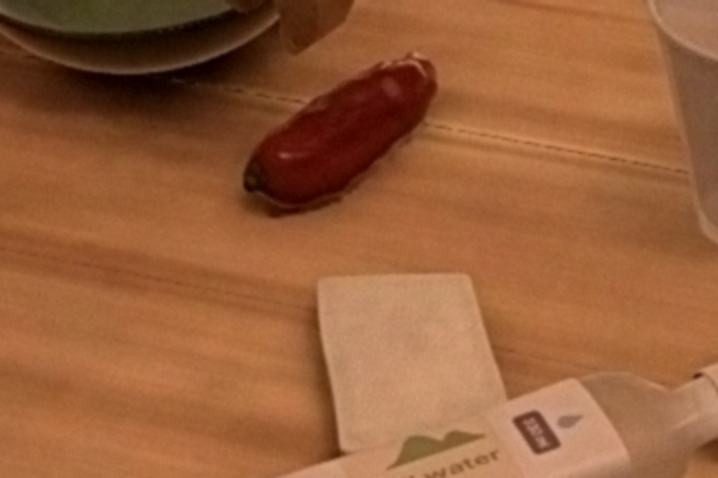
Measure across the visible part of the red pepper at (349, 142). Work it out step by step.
Physical span ≈ 4.3 cm
Edge pixels: (318, 97), (367, 168)
Apparent span = √((367 - 318)² + (168 - 97)²) = 86 px
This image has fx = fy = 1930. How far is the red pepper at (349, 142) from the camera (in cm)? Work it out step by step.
Depth = focal length × physical span / apparent span = 1930 × 4.3 / 86 = 96.5 cm
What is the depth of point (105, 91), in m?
1.021
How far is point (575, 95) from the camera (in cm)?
100.4
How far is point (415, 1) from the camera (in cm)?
107.6
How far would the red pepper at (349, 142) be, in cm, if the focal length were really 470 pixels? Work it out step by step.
Depth = focal length × physical span / apparent span = 470 × 4.3 / 86 = 23.5 cm
